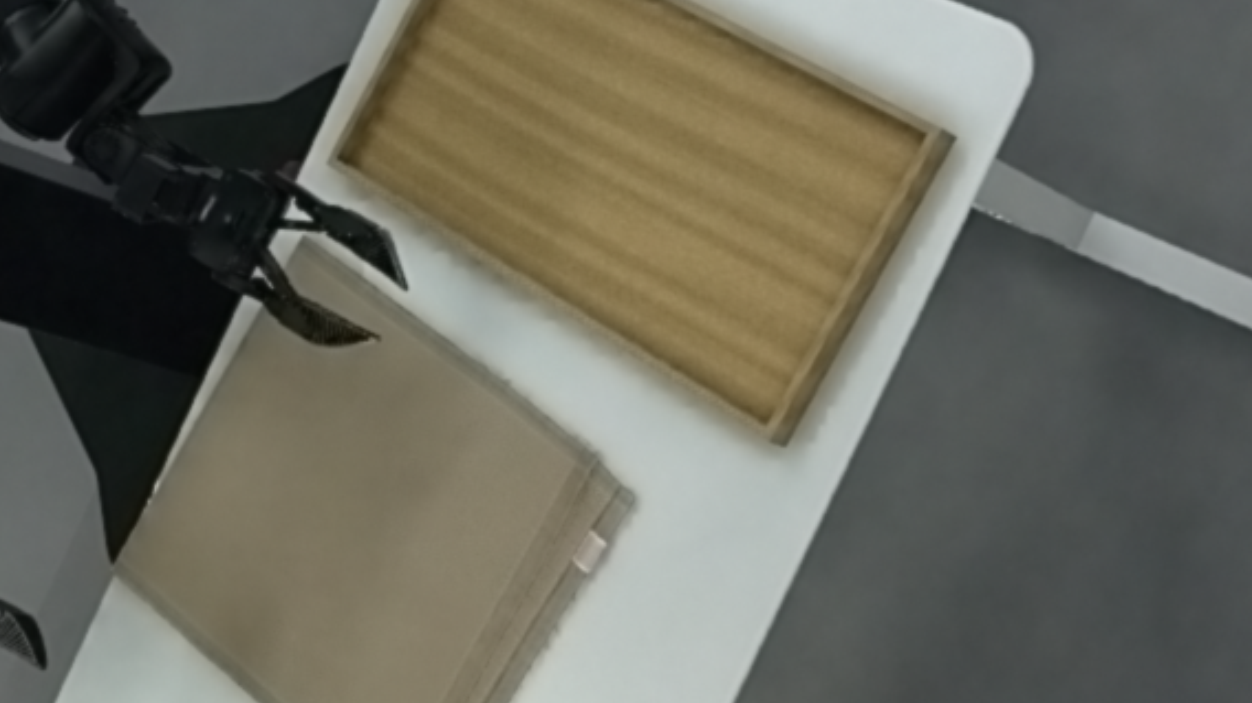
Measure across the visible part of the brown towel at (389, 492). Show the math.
Actual size ≈ 33.7 cm
Edges: (257, 700), (475, 359)
Size in pixels = √((475 - 257)² + (700 - 359)²) = 405 px
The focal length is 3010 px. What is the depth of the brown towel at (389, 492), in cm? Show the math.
Distance from the camera = focal length · actual size / size in pixels = 3010 · 33.7 / 405 = 250.5 cm
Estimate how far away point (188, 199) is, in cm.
238.8
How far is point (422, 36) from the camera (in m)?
2.520
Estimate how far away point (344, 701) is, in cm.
241.2
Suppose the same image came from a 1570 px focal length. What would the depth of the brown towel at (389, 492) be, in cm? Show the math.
Distance from the camera = focal length · actual size / size in pixels = 1570 · 33.7 / 405 = 130.6 cm
